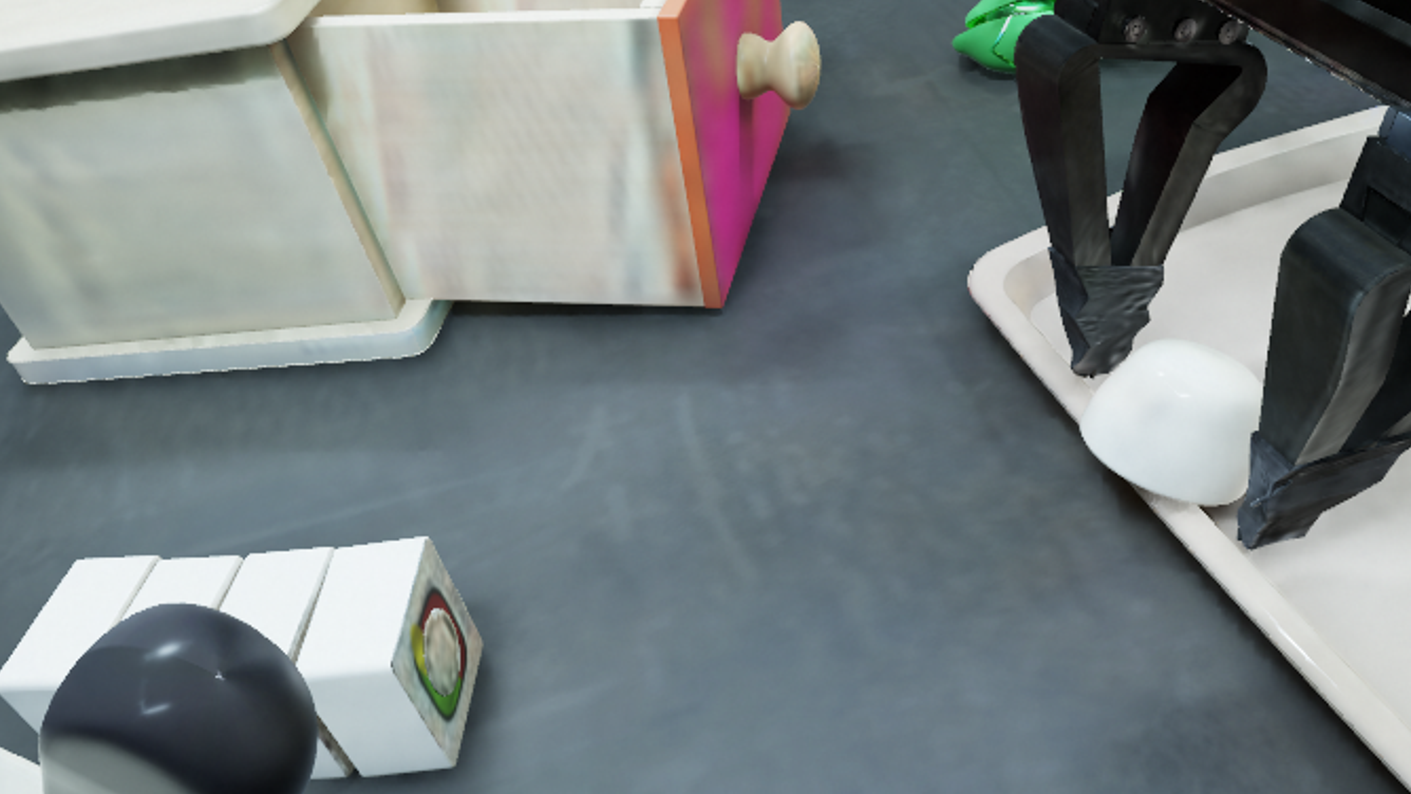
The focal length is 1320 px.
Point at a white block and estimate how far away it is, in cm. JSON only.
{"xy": [415, 651], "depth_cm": 27.1}
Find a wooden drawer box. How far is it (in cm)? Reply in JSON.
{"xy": [444, 121], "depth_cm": 36.2}
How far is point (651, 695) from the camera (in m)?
0.289
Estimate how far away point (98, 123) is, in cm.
36.8
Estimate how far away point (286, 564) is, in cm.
28.7
